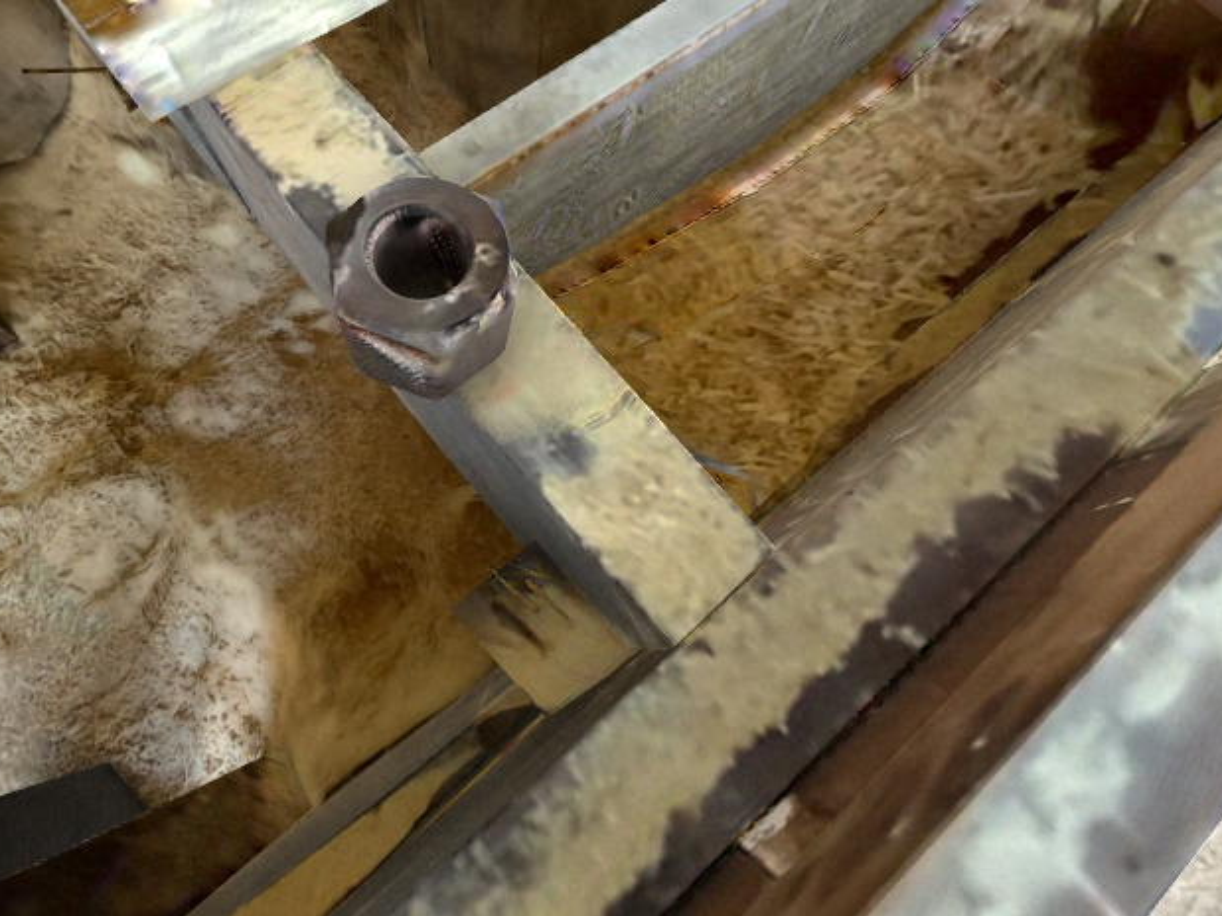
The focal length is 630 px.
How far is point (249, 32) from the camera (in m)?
0.184
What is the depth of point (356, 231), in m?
0.142
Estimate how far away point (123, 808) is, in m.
0.715
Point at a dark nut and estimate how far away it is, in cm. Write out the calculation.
Position in the image: (435, 344)
Edge pixels: (400, 173), (447, 396)
Apparent span = sqrt((447 - 400)^2 + (396 - 173)^2) = 228 px
True span ≈ 5.3 cm
Distance from the camera = focal length * true span / apparent span = 630 * 5.3 / 228 = 14.6 cm
